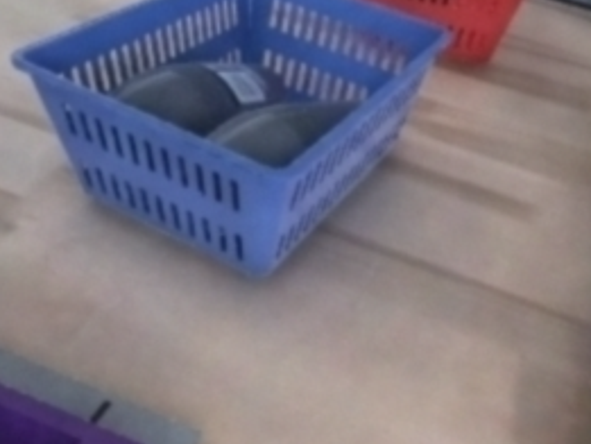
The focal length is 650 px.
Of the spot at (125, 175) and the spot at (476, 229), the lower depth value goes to the spot at (125, 175).
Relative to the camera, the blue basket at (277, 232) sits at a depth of 22.8 centimetres.
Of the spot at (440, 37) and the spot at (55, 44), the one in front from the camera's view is the spot at (55, 44).
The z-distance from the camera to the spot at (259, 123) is 24.2 centimetres.
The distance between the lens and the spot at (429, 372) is 22.1 centimetres.
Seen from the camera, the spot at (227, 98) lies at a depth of 28.0 centimetres.
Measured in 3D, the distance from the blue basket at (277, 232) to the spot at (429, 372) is 7.2 centimetres.
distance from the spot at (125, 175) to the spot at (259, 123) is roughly 5.3 centimetres
